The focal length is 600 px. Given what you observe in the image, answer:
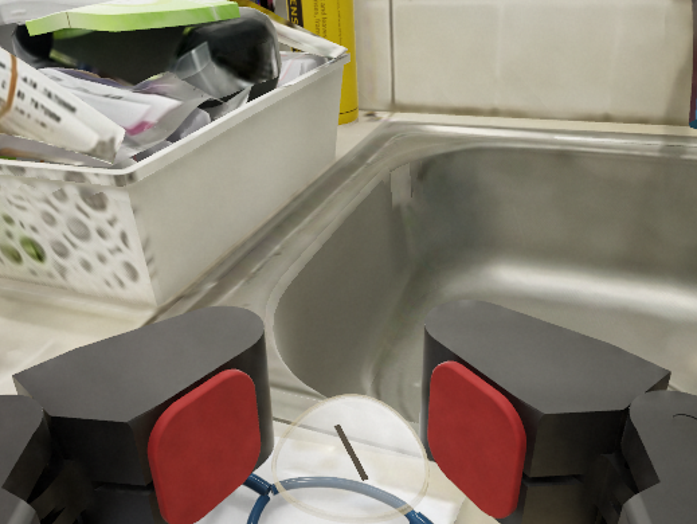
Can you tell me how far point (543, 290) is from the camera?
1.758ft

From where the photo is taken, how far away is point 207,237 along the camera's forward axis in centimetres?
33.3

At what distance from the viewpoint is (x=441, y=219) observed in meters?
0.540

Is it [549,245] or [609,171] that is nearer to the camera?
[609,171]

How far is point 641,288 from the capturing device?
51.5 cm

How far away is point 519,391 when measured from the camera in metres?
0.127

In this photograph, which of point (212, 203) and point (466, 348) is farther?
point (212, 203)

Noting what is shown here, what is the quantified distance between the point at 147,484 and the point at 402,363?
0.346m

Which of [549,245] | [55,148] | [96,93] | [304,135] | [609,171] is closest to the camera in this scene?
[55,148]

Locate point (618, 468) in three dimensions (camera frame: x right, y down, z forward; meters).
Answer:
(0.056, 0.043, 0.123)

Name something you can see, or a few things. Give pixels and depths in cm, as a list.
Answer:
- clear lens (355, 473): 15.5 cm
- plastic packet (165, 108): 31.3 cm
- white basket (172, 237): 30.1 cm

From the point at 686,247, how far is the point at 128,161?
44.1 cm

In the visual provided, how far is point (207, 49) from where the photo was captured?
0.329m

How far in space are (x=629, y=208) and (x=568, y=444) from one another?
16.88 inches

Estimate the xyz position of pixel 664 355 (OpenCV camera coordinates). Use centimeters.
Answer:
(24.8, 7.3, 46.6)

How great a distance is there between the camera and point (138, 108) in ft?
1.028

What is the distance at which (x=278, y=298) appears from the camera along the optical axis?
0.324 meters
